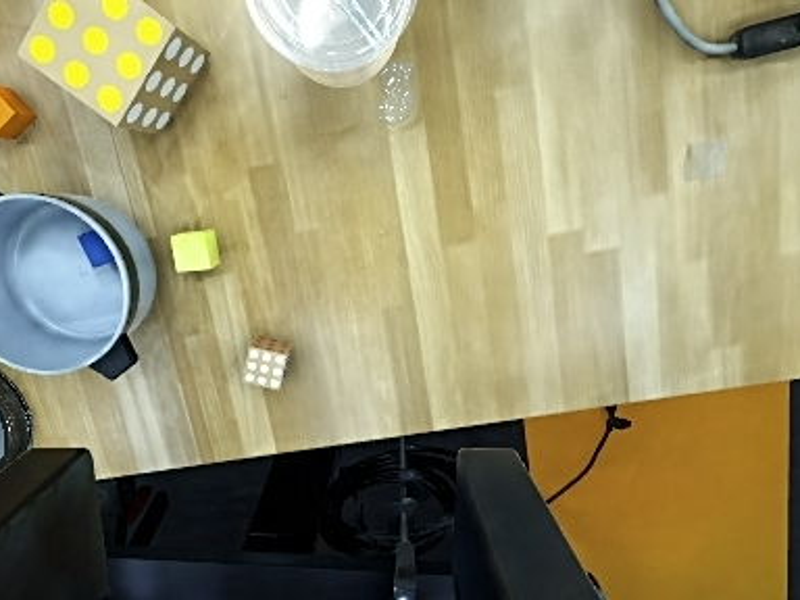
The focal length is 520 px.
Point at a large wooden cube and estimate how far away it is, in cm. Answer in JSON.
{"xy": [111, 51], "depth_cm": 30.6}
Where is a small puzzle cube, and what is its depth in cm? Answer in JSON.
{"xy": [261, 371], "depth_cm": 39.5}
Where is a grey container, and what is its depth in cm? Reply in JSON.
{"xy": [42, 288], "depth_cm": 40.9}
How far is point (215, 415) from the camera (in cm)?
43.7
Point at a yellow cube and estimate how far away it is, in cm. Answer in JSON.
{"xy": [190, 248], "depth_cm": 37.7}
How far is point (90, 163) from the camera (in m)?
0.390
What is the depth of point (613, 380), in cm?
42.4
